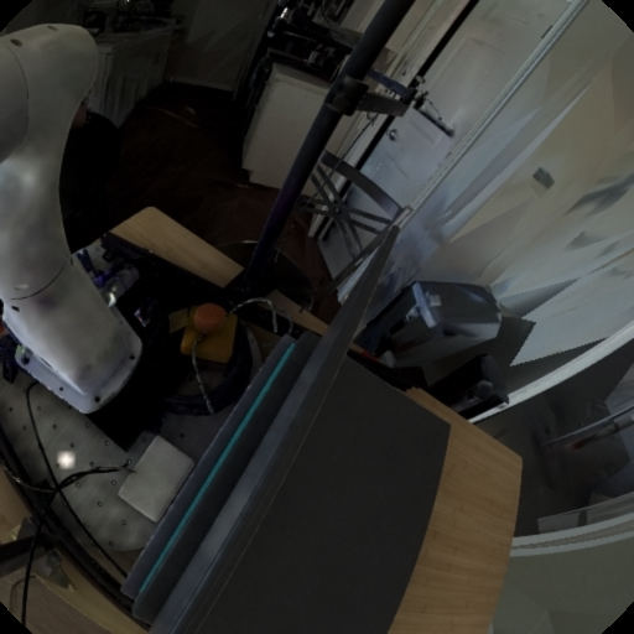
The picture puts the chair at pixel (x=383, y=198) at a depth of 904 millimetres.
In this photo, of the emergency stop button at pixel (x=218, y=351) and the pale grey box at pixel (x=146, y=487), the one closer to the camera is the pale grey box.
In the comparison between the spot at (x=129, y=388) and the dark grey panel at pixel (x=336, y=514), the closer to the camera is the dark grey panel at pixel (x=336, y=514).
